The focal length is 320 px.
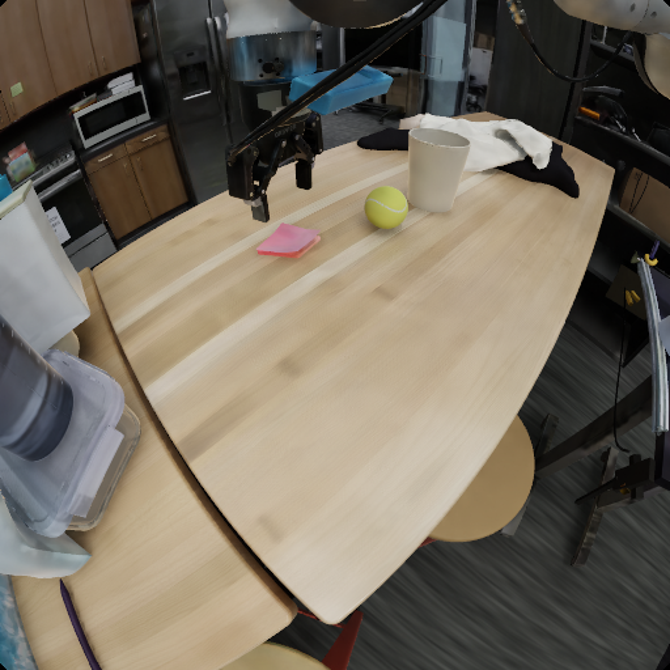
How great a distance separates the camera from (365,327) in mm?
344

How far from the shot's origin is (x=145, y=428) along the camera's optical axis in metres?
0.275

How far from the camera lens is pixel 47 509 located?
6.14 inches

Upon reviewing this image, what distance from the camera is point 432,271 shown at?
0.398 meters

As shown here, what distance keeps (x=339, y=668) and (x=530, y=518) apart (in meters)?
1.009

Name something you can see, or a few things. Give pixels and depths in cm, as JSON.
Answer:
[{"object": "white cup", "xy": [435, 181], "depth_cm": 43.7}, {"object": "black shirt", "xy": [551, 173], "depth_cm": 56.9}]

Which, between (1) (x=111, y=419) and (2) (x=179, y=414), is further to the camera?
(2) (x=179, y=414)

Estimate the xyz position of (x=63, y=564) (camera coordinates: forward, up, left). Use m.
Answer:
(0.153, -0.195, 0.230)

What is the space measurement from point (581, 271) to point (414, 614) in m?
1.189

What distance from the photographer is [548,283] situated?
38.5cm

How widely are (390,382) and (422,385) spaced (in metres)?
0.031

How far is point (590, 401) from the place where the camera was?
1322mm

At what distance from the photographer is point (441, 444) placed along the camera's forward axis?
263 millimetres

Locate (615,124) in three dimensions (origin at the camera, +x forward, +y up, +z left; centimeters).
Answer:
(88.3, 100.0, -133.7)

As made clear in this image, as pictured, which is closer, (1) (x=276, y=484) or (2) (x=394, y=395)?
(1) (x=276, y=484)

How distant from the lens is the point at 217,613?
17.6 centimetres

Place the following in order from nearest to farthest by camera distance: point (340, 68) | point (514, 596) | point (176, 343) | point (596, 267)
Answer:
1. point (340, 68)
2. point (176, 343)
3. point (514, 596)
4. point (596, 267)

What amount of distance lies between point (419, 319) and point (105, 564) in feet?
1.345
